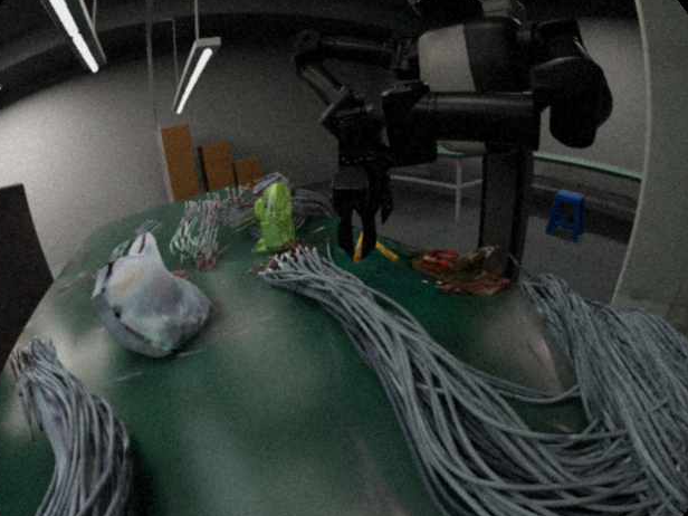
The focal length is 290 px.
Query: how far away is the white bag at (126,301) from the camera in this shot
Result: About 37.4 centimeters from the camera.
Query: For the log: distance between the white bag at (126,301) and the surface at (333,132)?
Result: Looks like 60.8 centimeters.
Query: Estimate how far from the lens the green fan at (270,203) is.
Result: 70.4 centimeters.
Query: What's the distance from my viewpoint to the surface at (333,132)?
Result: 71.4 centimeters.
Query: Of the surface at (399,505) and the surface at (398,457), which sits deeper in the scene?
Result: That's the surface at (398,457).
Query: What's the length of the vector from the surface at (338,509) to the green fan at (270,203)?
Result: ~64.7 centimeters
